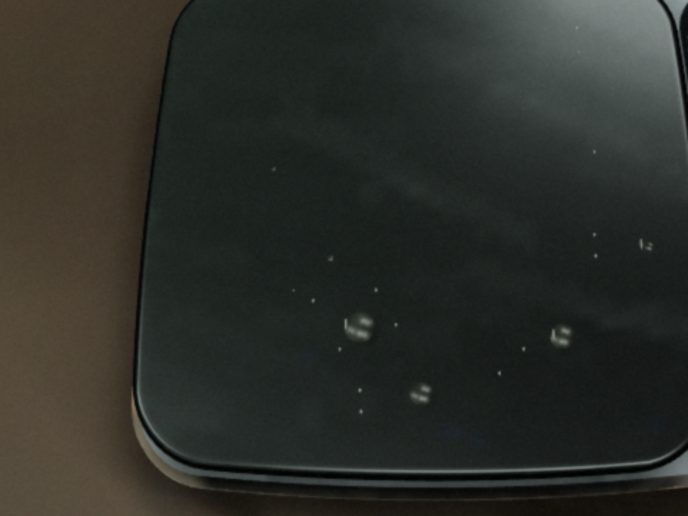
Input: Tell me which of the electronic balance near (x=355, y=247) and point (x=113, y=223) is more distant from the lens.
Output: point (x=113, y=223)
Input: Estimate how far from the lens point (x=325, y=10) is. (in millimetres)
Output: 185
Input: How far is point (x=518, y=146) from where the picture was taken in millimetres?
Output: 170
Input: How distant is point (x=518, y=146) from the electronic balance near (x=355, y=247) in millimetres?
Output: 47
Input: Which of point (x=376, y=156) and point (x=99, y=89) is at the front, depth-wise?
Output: point (x=376, y=156)
